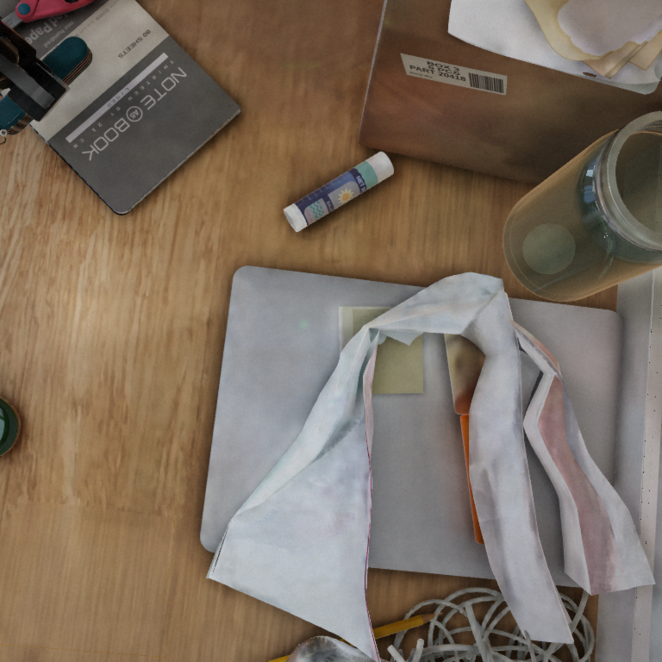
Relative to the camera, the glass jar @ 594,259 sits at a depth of 17.1 inches.
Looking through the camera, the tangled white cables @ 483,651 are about 17.8 inches away.
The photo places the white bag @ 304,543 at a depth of 18.8 inches.
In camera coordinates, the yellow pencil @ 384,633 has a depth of 19.9 inches.
